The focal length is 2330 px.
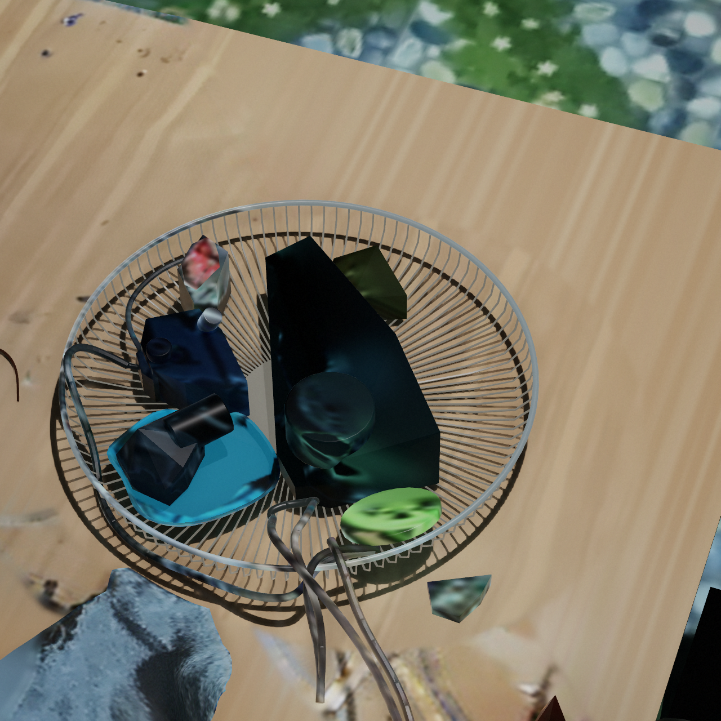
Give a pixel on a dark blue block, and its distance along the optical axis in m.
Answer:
[203, 365], 1.594 m

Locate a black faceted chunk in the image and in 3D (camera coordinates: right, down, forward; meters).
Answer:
(174,448), at (-0.123, 0.058, 1.548)

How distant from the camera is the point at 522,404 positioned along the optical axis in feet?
5.268

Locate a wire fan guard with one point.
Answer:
(116, 270)

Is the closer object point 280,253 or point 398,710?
point 398,710

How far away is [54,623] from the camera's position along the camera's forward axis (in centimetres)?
151.1

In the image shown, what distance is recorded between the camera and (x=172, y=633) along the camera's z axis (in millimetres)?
1493

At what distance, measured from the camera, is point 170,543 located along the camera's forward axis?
1.504 meters

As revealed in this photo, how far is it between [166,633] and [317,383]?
0.193 metres

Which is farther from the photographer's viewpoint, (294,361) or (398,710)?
(294,361)

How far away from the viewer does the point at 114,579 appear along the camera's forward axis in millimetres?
1524

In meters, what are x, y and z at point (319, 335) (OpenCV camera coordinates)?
(-0.028, -0.017, 1.597)

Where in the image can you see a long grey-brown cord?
[375, 671]

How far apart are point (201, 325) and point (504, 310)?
215 mm

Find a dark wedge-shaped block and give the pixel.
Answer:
(348, 410)

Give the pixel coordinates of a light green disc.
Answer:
[421, 505]

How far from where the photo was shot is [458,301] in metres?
1.675

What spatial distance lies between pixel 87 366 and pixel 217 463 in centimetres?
12.6

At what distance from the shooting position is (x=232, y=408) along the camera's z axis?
5.236 ft

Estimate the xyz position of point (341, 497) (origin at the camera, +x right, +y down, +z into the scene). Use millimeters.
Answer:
(-13, 91, 1555)

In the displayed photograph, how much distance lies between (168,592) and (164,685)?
3.11 inches

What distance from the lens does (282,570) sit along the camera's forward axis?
149.1 centimetres
